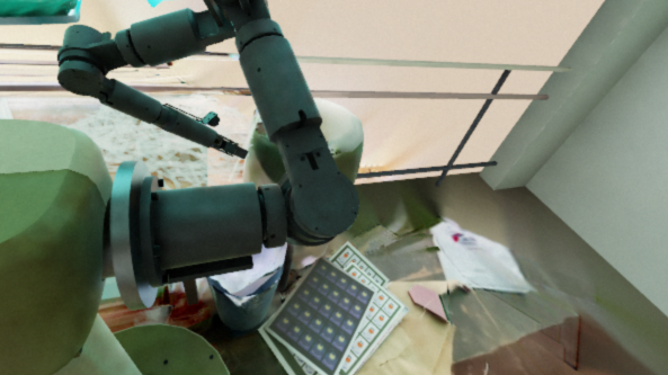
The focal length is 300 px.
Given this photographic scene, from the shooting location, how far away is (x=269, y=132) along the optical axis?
1.185 ft

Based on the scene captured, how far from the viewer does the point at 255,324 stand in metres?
1.326

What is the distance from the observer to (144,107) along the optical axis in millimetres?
499

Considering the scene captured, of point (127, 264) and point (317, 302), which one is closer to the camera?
point (127, 264)

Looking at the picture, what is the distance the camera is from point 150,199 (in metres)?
0.302

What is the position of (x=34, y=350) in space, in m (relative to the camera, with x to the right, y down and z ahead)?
(-0.287, 0.155, 0.274)

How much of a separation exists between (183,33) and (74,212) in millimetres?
315

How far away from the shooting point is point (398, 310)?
152.1 cm

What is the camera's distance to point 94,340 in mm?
443

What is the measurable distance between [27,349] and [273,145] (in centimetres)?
86.8

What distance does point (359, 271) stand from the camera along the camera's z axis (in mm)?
1638

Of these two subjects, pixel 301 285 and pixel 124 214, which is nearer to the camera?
pixel 124 214

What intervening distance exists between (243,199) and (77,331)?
217 millimetres

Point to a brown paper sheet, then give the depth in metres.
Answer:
(395, 357), 1.391 metres

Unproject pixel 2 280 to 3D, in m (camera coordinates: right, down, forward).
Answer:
(-0.238, 0.067, 0.203)

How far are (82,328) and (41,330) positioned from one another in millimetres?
57

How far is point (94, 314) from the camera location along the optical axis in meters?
0.328

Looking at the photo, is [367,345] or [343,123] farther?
[367,345]
